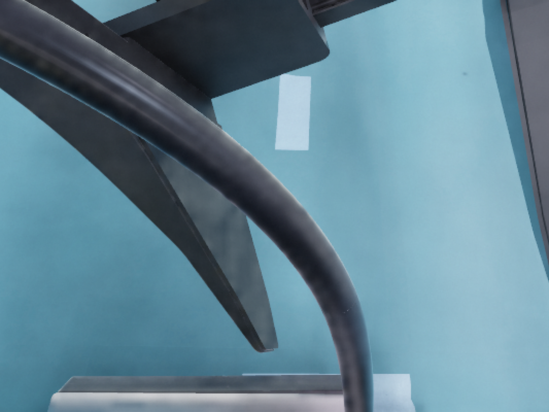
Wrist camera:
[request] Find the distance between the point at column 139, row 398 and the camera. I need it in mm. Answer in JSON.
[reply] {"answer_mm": 211}
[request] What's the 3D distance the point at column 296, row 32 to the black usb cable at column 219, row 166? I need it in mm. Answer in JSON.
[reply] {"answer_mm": 139}
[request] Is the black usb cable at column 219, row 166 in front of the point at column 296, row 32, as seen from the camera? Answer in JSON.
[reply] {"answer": true}
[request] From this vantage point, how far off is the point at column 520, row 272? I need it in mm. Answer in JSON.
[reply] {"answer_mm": 297}
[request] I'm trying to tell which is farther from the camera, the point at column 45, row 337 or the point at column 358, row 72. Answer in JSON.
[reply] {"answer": "point at column 358, row 72"}
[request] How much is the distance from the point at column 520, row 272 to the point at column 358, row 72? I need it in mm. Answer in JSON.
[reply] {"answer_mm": 153}
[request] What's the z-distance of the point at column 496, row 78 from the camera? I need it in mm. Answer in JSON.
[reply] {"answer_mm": 174}
